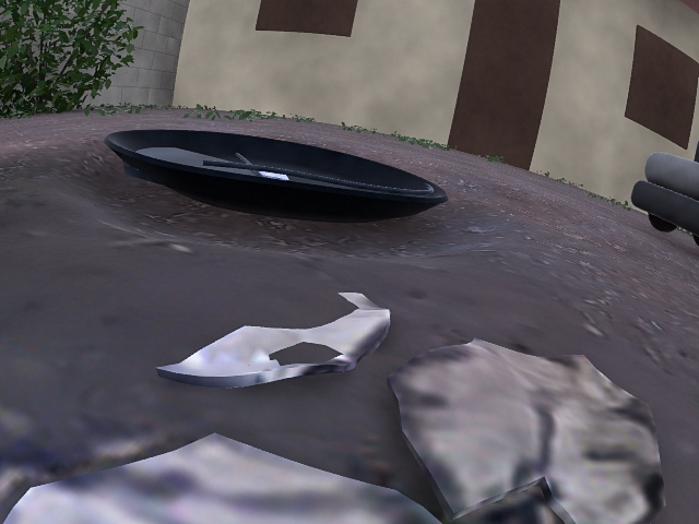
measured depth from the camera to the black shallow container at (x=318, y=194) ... 26 centimeters
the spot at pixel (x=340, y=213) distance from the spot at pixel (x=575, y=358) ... 22 centimeters
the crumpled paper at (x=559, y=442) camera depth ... 6 centimeters
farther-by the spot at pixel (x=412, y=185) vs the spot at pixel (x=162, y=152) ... 7 centimeters
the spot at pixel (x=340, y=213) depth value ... 29 centimeters
